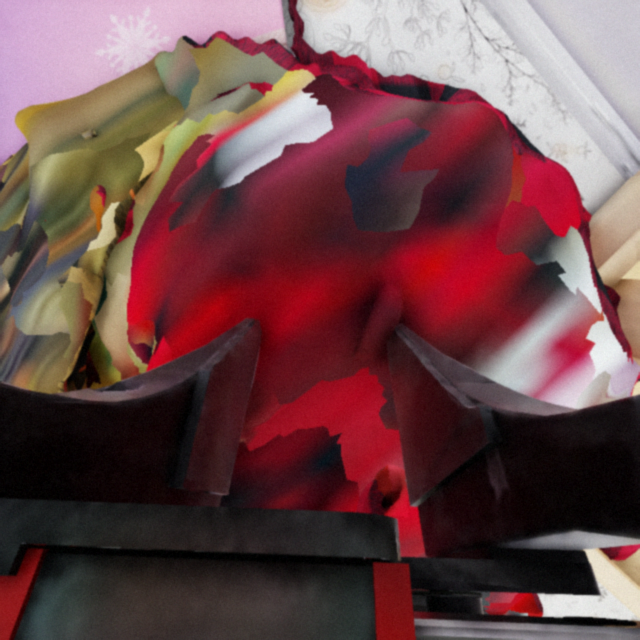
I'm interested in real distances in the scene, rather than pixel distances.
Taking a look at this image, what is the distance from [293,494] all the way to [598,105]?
0.327 metres

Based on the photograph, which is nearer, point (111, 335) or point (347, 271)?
point (347, 271)

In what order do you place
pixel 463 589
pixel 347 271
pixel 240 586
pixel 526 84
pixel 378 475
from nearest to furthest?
pixel 240 586 → pixel 463 589 → pixel 347 271 → pixel 378 475 → pixel 526 84

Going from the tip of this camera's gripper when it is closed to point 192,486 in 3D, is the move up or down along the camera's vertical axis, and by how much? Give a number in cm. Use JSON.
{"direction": "down", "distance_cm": 3.9}

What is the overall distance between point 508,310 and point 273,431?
0.115 metres

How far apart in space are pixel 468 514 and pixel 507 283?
114 millimetres

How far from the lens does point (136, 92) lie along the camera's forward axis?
0.192 metres

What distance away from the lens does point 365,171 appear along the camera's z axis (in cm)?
16.2

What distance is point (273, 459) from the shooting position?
15.7cm

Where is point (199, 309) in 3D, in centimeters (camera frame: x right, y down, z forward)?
(-5.1, -0.4, 15.5)

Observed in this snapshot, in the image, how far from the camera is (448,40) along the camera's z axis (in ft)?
0.786

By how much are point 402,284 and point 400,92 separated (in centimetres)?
14.4

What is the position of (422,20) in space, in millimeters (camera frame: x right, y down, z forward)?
(67, -196, 237)

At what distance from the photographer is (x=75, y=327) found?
168mm

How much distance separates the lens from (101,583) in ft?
0.090

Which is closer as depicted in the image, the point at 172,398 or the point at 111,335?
the point at 172,398

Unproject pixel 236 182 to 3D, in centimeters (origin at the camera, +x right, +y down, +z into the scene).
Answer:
(-3.4, -5.6, 14.8)

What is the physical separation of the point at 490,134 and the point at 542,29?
0.505 ft

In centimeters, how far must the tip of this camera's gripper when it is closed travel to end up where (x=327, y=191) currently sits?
5.4

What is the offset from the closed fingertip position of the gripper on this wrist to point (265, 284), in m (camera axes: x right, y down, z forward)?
(-0.024, -0.014, 0.008)

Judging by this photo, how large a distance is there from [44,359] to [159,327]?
5.6cm

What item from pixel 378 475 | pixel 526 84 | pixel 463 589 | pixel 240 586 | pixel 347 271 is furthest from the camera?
pixel 526 84

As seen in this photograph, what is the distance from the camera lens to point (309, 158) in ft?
0.514

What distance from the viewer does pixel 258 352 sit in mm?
151

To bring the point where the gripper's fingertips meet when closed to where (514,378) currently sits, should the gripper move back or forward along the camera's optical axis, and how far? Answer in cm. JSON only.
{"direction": "forward", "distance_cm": 2.0}

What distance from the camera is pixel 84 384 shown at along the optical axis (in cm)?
20.3

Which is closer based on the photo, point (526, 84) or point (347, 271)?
point (347, 271)
